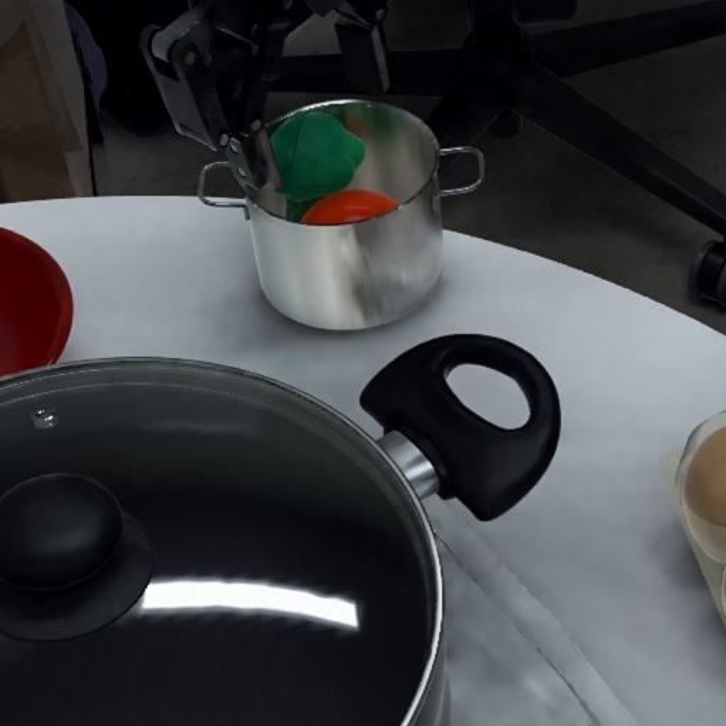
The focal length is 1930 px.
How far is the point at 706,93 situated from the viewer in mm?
2176

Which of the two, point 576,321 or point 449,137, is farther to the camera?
point 449,137

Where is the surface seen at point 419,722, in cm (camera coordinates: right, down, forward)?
(1.8, 11.1, 60.0)

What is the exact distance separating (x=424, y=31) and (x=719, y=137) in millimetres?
407

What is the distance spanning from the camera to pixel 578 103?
1987mm

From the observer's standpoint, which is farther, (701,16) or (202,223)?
(701,16)

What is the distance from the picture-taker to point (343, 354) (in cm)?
88.1

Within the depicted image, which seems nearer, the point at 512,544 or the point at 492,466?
the point at 492,466

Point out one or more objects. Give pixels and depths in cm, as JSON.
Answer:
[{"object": "black pot", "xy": [483, 483], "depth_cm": 67.3}]

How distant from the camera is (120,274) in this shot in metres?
0.938

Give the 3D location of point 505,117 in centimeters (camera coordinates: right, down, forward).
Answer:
(15.3, -26.5, 207.6)

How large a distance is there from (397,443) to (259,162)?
0.646 ft

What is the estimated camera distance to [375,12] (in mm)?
850

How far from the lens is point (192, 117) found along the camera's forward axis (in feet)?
2.612

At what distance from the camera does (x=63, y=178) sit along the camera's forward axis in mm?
1197

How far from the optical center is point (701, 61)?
87.43 inches

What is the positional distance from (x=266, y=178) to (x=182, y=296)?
99mm

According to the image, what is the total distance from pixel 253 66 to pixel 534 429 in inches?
8.66
